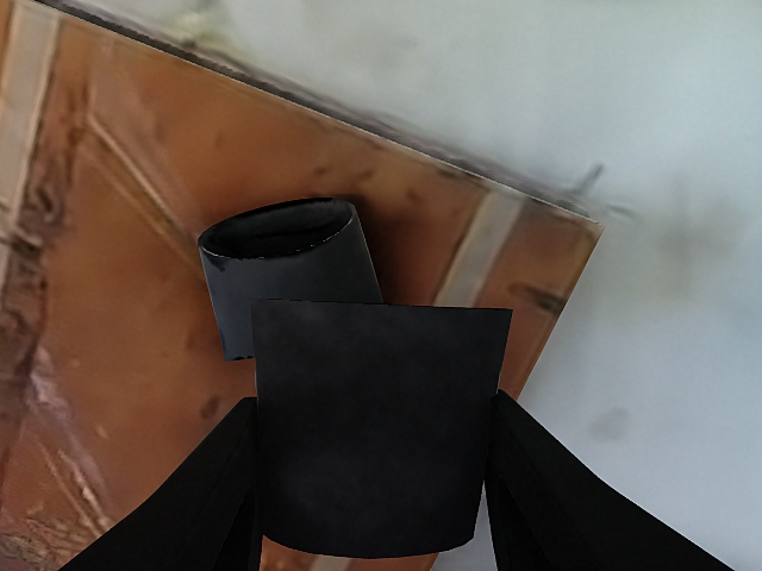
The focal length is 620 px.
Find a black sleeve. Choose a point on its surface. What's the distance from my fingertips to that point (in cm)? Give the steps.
Where the fingertips would meet: pixel (373, 419), depth ≈ 11.1 cm
Black sleeve: pixel (325, 370), depth ≈ 9.9 cm
Forward = object depth − fingertip depth = 9.9 − 11.1 = -1.2 cm
Right of the fingertips ≈ -0.8 cm
Down from the fingertips ≈ -1.0 cm
Distance = √(forward² + right² + down²) = √((-1.2)² + (-0.8)² + (-1.0)²) = 1.8 cm
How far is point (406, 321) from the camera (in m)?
0.099
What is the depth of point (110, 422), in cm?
16.2
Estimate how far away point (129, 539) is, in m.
0.066
